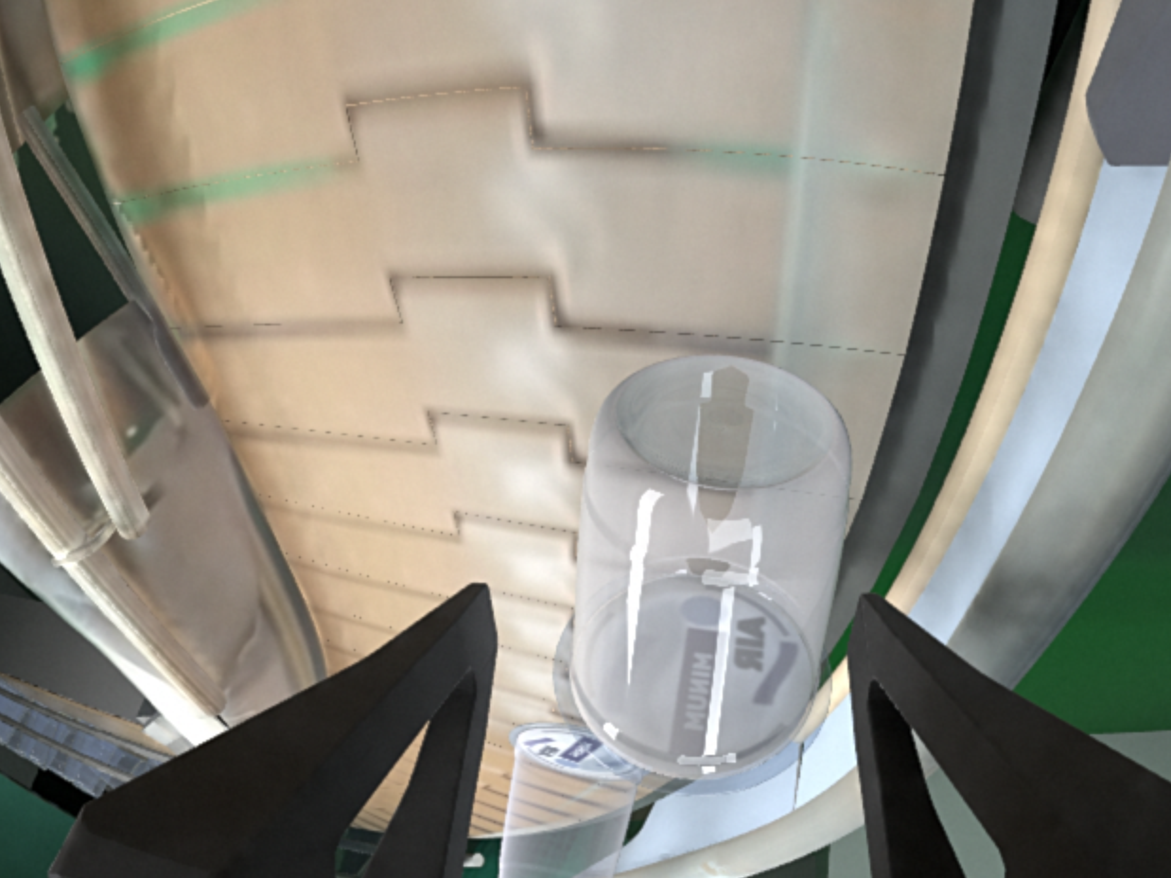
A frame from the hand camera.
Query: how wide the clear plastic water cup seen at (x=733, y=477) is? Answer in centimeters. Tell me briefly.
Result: About 4.8 cm, judging by the image.
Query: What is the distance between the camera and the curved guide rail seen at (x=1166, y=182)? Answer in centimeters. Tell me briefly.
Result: Around 5.6 cm.
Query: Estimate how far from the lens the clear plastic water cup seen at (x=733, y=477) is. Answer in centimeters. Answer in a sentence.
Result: The camera is 10.8 cm from the clear plastic water cup seen at (x=733, y=477).
